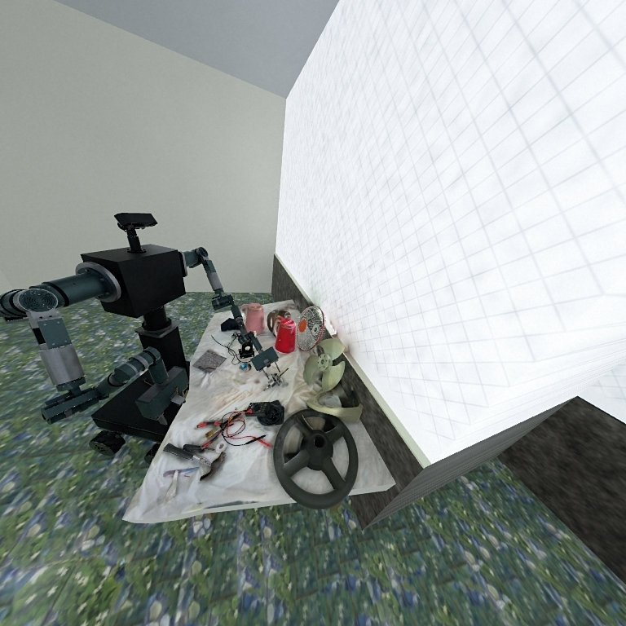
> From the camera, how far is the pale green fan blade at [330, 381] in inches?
44.4 in
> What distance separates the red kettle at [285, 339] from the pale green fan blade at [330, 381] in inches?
17.9 in
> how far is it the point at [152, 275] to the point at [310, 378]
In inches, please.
40.9 in
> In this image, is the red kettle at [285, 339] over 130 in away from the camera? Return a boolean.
False
